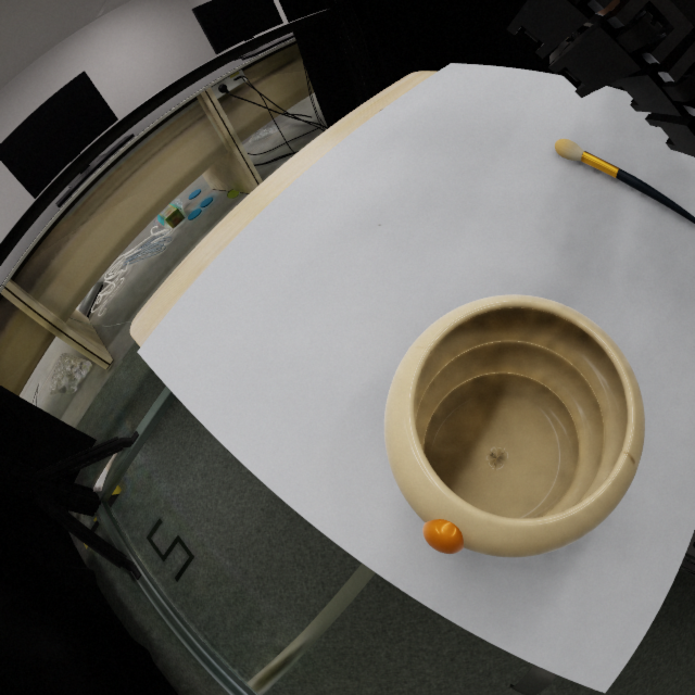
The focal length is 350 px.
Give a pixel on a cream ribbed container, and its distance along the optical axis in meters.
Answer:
[493, 409], 0.200 meters

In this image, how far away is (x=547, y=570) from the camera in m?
0.143

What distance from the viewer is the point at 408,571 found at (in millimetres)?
169

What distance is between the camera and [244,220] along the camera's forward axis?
0.441 meters

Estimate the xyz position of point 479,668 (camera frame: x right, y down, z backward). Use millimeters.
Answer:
(296, 719, -496)

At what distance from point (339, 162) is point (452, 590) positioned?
1.512 feet

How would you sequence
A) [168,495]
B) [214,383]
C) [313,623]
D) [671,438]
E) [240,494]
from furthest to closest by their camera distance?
[168,495] > [240,494] > [313,623] > [214,383] > [671,438]

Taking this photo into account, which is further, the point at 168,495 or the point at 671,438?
the point at 168,495

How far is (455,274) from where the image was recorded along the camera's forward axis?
264 millimetres

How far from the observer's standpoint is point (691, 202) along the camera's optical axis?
0.724 ft

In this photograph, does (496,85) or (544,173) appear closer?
(544,173)

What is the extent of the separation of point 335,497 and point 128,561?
1079 millimetres

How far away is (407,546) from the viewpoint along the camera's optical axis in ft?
0.580

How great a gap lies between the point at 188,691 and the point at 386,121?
4.848 ft

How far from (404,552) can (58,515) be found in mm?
1145

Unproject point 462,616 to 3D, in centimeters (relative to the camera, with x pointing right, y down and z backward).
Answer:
(6.4, 15.1, -14.6)

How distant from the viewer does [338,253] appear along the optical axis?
1.032 feet

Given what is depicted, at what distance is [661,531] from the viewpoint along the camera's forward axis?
12.5 cm
